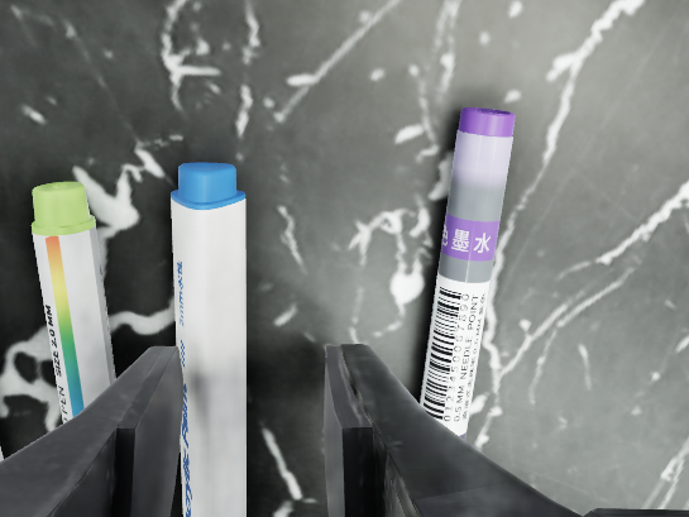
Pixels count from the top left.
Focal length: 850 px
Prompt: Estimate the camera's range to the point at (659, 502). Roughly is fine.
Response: 18cm

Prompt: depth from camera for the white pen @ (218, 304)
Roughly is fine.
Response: 15cm

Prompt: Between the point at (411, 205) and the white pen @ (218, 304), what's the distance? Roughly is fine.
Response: 4cm

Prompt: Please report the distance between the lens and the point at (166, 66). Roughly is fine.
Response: 15cm

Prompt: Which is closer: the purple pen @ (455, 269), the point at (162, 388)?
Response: the point at (162, 388)

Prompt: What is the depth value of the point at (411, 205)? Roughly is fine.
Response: 16cm

